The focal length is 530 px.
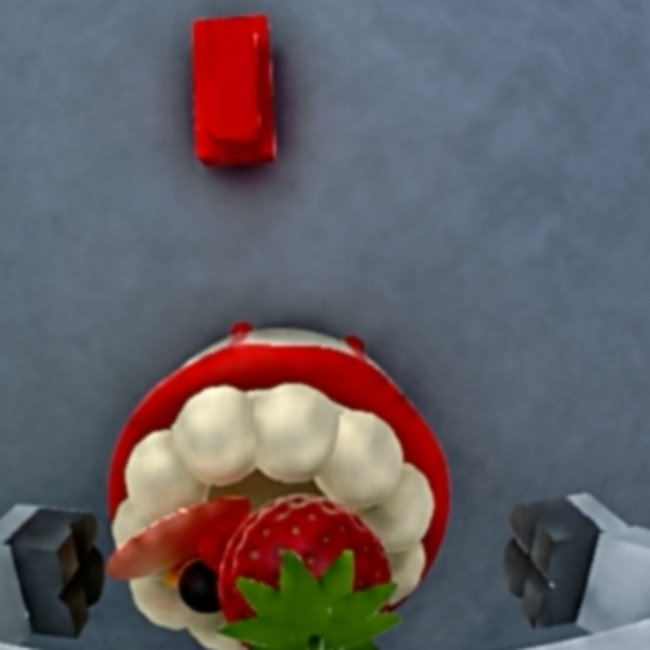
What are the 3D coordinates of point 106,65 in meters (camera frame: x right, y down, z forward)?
(-0.050, -0.062, 0.107)

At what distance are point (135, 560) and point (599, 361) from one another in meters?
0.115

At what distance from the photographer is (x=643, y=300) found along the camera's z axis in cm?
12.3

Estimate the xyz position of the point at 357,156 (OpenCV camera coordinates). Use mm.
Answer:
(8, -37, 114)

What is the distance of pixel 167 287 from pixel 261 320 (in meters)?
0.022

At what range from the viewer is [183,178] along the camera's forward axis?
0.111m

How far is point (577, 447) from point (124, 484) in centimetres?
10.9

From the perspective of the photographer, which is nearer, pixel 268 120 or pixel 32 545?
pixel 32 545

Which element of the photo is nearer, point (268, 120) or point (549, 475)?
point (268, 120)

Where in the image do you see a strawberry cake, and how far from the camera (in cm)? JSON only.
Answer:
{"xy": [237, 447], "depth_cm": 7.4}

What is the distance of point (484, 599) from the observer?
0.425 feet

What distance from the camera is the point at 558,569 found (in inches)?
2.82

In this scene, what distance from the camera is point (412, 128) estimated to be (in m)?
0.114

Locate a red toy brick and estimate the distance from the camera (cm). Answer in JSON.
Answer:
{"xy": [244, 98], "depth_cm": 9.7}

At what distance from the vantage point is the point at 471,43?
11.2 centimetres

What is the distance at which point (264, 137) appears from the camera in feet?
0.335

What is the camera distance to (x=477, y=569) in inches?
5.04

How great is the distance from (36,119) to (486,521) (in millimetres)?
150

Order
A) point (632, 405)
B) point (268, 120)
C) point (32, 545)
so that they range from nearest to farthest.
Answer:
point (32, 545), point (268, 120), point (632, 405)
